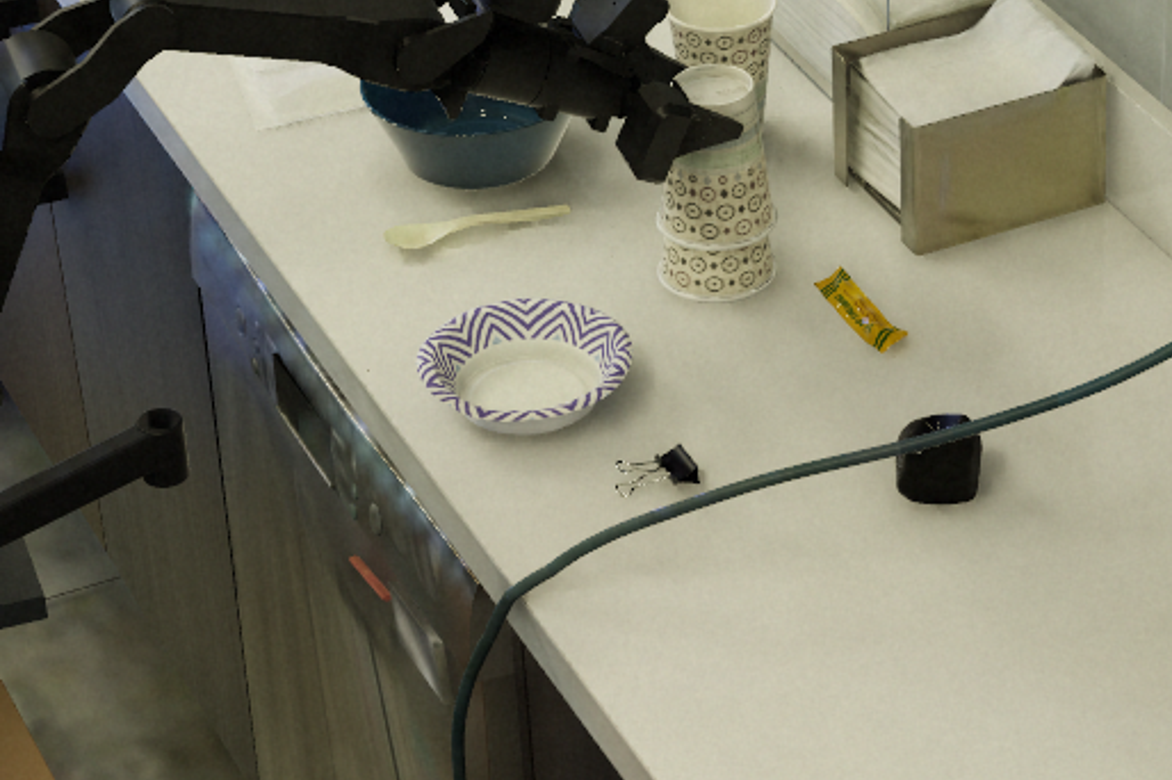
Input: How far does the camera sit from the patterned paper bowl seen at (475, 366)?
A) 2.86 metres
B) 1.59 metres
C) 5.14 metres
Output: A)
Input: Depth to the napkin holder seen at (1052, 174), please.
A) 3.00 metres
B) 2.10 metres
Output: A)
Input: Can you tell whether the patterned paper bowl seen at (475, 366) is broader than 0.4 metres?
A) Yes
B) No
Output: B)
